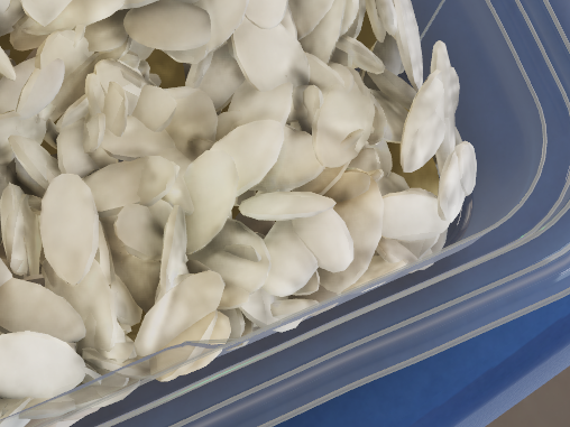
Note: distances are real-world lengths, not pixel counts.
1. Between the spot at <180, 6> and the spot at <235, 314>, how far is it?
50 mm
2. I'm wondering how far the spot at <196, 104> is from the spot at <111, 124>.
15 mm
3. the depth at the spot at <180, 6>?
609 mm
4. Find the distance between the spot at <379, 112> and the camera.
614 mm
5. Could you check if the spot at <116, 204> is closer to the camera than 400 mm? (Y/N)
N
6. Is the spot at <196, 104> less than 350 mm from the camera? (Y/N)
N
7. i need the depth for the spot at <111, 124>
606 mm
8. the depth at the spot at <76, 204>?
598 mm
